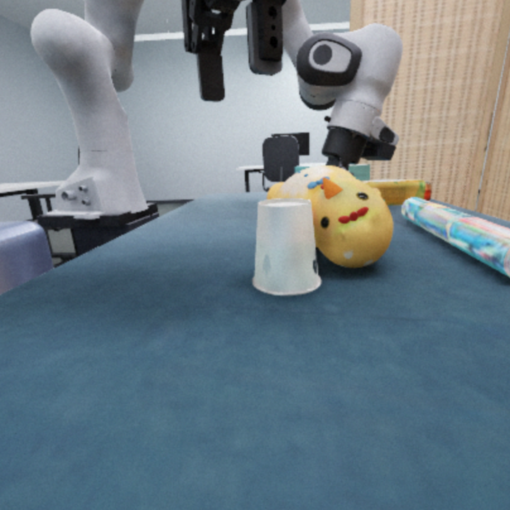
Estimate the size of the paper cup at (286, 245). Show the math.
True span ≈ 10.3 cm
Edges: (286, 198), (286, 295)
Apparent span = 295 - 198 = 97 px
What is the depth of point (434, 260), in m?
0.356
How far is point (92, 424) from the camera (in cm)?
15.3
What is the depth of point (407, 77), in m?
1.020
